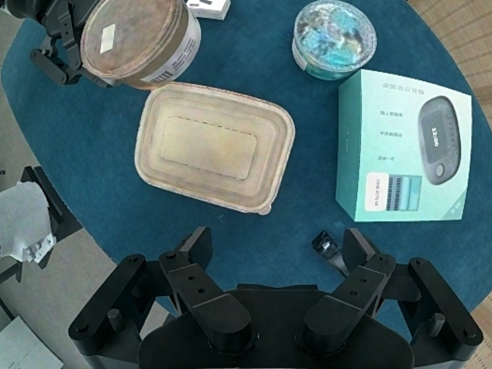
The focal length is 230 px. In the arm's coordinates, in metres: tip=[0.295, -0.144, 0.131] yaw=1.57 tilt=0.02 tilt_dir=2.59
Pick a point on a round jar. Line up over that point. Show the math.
Round jar: pixel (170, 59)
Spot straight below the gripper: (276, 195)
Offset right in the picture ≈ -0.077 m
Offset up in the picture ≈ 0.127 m
Picture right, in the arm's axes = (cos(yaw), sin(yaw)) = (cos(1.57), sin(1.57)) = (0.001, 1.000)
Picture up, in the arm's axes = (-sin(yaw), cos(yaw)) = (-1.000, 0.001)
Move = offset right · picture right + offset up · picture up = -0.077 · (0.001, 1.000) + 0.127 · (-1.000, 0.001) = (-0.127, -0.077) m
New position = tip + move = (0.295, -0.144) + (-0.127, -0.077) = (0.168, -0.221) m
Distance to move = √((-0.127)² + (-0.077)²) = 0.149 m
Lined up to begin with (within 0.02 m)? 0.149 ≥ 0.02, so no
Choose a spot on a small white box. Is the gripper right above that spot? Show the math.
Small white box: pixel (204, 2)
Spot straight below the gripper: (276, 195)
Offset right in the picture ≈ -0.099 m
Offset up in the picture ≈ 0.272 m
Picture right, in the arm's axes = (cos(yaw), sin(yaw)) = (cos(1.57), sin(1.57)) = (0.001, 1.000)
Picture up, in the arm's axes = (-sin(yaw), cos(yaw)) = (-1.000, 0.001)
Move = offset right · picture right + offset up · picture up = -0.099 · (0.001, 1.000) + 0.272 · (-1.000, 0.001) = (-0.272, -0.099) m
New position = tip + move = (0.295, -0.144) + (-0.272, -0.099) = (0.023, -0.243) m
Distance to move = √((-0.272)² + (-0.099)²) = 0.289 m
Lined up (within 0.02 m)? 0.289 ≥ 0.02, so no
